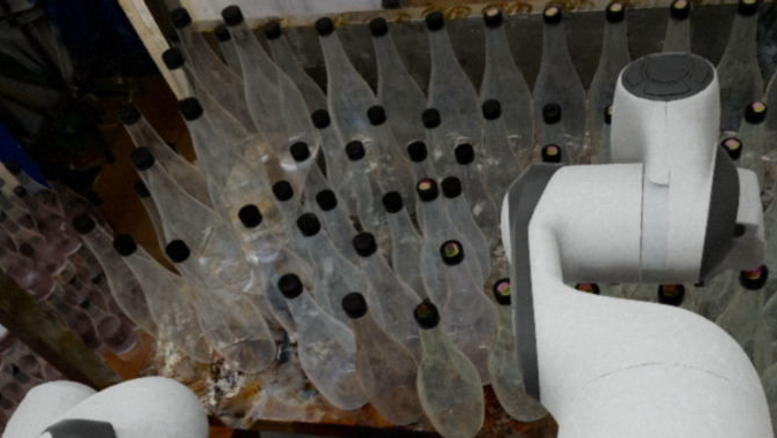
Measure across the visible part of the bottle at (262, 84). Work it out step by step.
True span ≈ 7.3 cm
Opposite edges: (245, 93), (284, 73)
Span in pixels = √((284 − 245)² + (93 − 73)²) = 44 px
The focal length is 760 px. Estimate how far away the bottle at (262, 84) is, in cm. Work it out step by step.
Distance from the camera = focal length × true span / span in pixels = 760 × 7.3 / 44 = 126.1 cm
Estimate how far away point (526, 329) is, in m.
0.468
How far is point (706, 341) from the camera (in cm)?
39.5
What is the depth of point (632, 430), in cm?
34.8
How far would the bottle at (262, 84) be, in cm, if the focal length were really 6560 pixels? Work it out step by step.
Distance from the camera = focal length × true span / span in pixels = 6560 × 7.3 / 44 = 1088.4 cm
